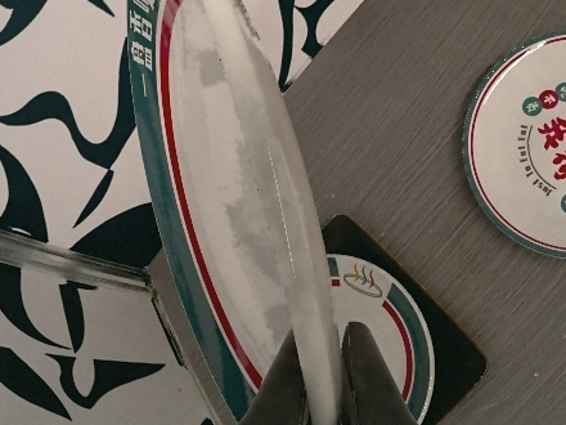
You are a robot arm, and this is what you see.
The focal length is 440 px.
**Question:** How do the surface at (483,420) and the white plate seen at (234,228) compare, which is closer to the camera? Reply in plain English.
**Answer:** The white plate seen at (234,228) is in front.

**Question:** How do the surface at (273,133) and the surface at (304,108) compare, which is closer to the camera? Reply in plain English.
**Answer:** The surface at (273,133) is in front.

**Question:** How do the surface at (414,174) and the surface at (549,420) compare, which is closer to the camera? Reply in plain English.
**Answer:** The surface at (549,420) is in front.

